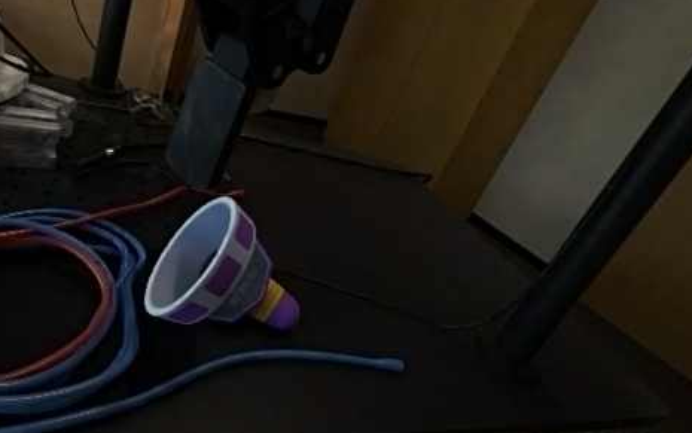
The toy seen at 216,262 lies at roughly 23.9 cm from the camera.
The spot at pixel 148,403 sits 24.6 cm from the camera.
When the spot at pixel 332,156 and the spot at pixel 157,82 are compared by camera distance, the farther is the spot at pixel 157,82.
The spot at pixel 218,429 appears at a camera distance of 25.3 cm.
Going straight from the toy seen at 216,262 to the spot at pixel 332,156 covers 54.6 cm.
